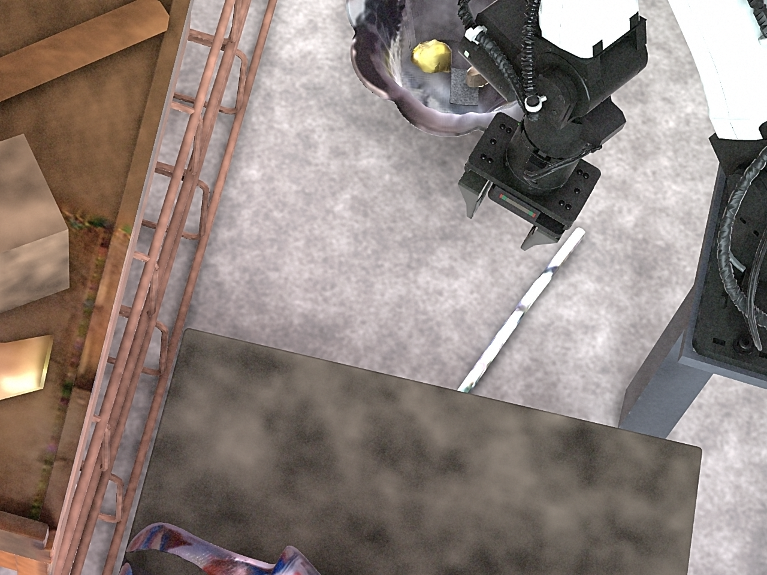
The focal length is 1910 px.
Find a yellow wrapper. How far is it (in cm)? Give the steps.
Position in the image: (427, 54)
Endpoints: (411, 56), (451, 56)
Span in the image = 451 - 411 = 40 px
True span: about 4.1 cm
Depth = focal length * true span / span in the image = 1910 * 4.1 / 40 = 195.8 cm
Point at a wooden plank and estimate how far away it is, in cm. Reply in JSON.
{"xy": [33, 61], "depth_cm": 126.2}
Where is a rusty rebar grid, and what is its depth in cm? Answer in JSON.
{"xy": [124, 372], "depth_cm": 155.4}
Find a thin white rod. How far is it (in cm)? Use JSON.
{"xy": [533, 294], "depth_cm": 176.8}
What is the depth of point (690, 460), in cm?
150.6
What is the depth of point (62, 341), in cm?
119.3
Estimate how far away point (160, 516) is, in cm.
142.6
